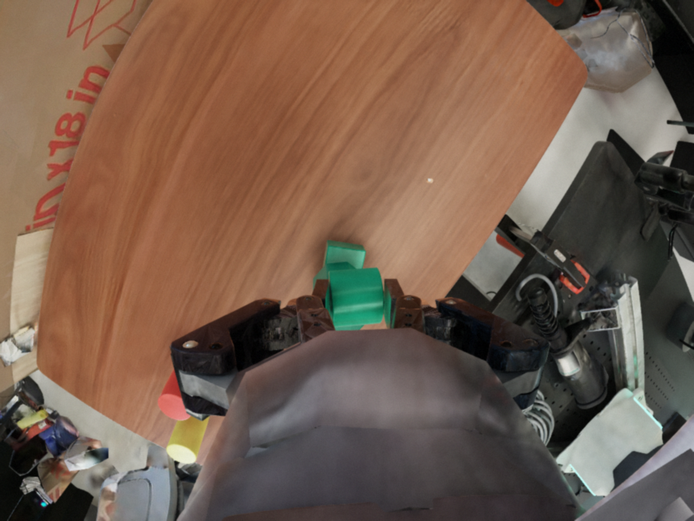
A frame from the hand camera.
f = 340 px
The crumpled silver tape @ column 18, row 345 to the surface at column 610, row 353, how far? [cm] 76.9
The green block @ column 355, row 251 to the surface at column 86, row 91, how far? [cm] 26.2
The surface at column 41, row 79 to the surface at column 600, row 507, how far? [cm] 30.3
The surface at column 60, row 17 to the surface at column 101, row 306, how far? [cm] 24.8
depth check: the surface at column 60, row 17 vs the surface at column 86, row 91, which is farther surface at column 86, row 91
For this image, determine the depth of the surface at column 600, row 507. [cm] 1.0
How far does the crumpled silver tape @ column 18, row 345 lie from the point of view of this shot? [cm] 24.2
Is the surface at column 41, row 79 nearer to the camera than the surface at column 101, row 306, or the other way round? surface at column 41, row 79
